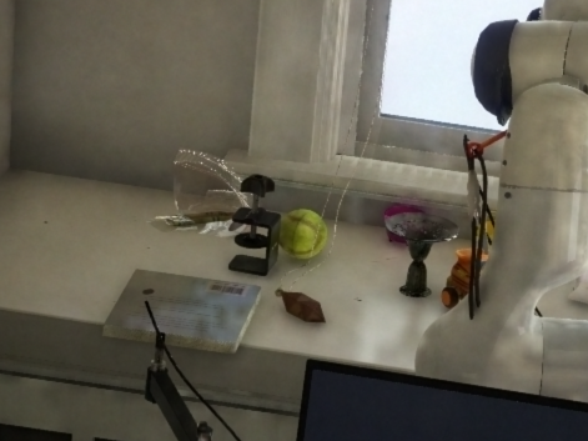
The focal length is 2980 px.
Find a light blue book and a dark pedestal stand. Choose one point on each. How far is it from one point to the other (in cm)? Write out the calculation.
Light blue book: at (187, 314), depth ≈ 358.1 cm
Dark pedestal stand: at (413, 280), depth ≈ 373.9 cm
Difference in the image plane ≈ 27.2 cm
Depth difference = 373.9 - 358.1 = 15.8 cm
Straight-line distance = √(difference in the image plane² + depth difference²) = √(27.2² + 15.8²) = 31.5 cm
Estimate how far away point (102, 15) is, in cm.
393.4
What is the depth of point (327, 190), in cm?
392.8
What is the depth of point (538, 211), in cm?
311.3
